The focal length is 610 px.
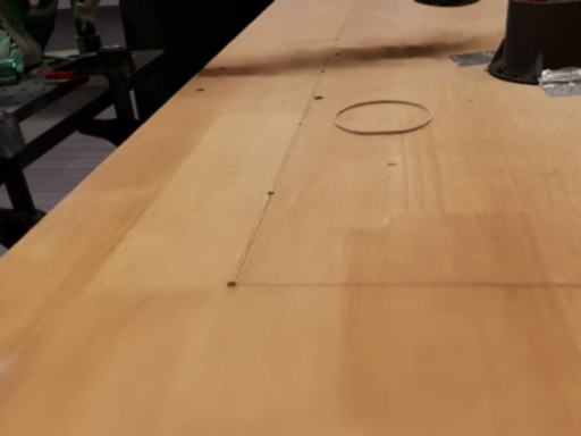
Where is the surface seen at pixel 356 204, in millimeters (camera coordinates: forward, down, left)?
(368, -8, -40)

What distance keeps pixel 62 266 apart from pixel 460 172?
24.9 cm

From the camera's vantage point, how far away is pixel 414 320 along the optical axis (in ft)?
0.877

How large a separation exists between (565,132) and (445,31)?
35.8cm

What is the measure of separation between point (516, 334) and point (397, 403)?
0.064m

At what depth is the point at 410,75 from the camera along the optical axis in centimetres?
59.9

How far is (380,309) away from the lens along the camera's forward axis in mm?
277

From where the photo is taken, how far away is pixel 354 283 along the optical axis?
296 millimetres

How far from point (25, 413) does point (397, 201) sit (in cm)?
22.9

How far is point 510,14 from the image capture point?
551 millimetres

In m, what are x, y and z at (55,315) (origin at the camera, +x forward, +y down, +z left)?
(0.295, 0.047, 0.114)

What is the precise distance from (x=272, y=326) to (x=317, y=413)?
0.184 feet

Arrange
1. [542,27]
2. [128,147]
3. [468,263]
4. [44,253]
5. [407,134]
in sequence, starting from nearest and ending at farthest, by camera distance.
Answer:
[468,263], [44,253], [407,134], [128,147], [542,27]

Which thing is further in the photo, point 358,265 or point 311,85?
point 311,85

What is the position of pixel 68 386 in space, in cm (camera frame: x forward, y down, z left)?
(25.0, 6.9, 9.1)

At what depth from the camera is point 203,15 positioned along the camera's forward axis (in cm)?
124.5

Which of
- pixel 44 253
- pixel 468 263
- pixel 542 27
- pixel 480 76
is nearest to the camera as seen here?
pixel 468 263

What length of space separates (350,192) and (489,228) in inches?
3.59

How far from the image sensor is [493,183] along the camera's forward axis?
1.239 feet

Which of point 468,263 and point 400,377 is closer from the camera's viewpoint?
point 400,377

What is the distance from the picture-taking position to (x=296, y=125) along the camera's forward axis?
0.501 meters

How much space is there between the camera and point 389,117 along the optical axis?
19.63 inches
